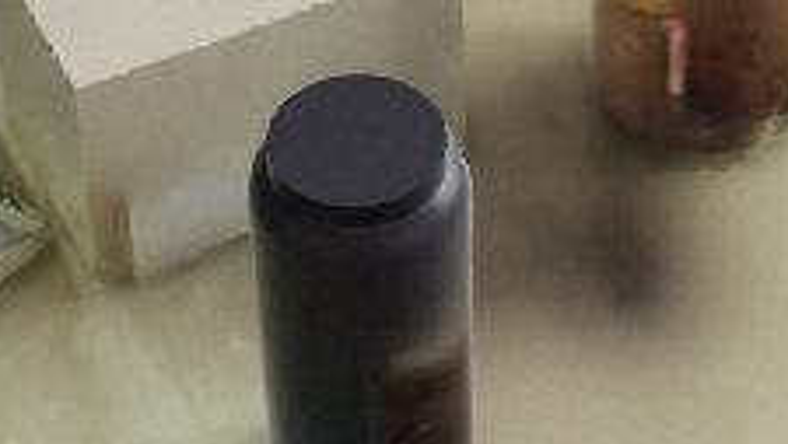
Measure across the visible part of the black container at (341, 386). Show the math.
Real size ≈ 9.0 cm
Edge pixels: (255, 317), (471, 314)
Apparent size = √((471 − 255)² + (317 − 314)²) = 216 px
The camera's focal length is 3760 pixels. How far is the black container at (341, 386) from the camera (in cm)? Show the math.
Distance = focal length × real size / apparent size = 3760 × 9.0 / 216 = 156.7 cm
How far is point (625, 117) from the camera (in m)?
1.800
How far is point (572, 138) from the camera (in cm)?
180.8
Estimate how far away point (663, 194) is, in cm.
178.6
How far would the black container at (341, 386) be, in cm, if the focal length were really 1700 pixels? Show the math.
Distance = focal length × real size / apparent size = 1700 × 9.0 / 216 = 70.8 cm
